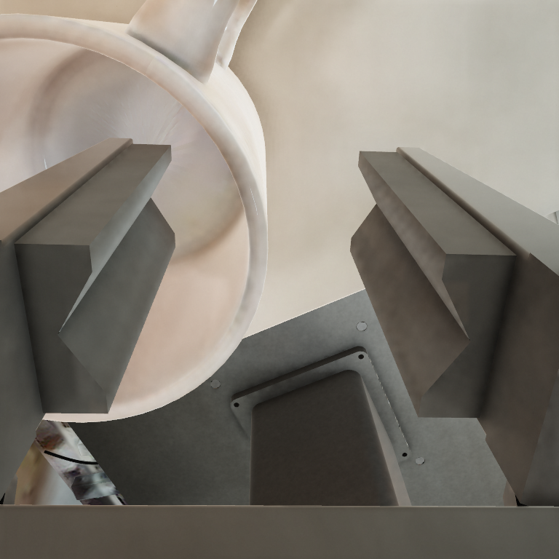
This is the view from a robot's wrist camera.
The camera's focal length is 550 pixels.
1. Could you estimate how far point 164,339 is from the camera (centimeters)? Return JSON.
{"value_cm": 14.3}
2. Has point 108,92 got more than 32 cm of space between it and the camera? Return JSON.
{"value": false}
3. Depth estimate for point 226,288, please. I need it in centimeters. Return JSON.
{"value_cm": 14.2}
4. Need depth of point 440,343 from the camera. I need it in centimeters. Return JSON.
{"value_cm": 6.7}
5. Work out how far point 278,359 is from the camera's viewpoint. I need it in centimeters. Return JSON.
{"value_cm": 64.4}
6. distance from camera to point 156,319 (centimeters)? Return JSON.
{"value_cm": 15.7}
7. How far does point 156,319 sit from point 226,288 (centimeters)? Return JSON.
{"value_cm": 2.8}
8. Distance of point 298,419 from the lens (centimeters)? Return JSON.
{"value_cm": 59.6}
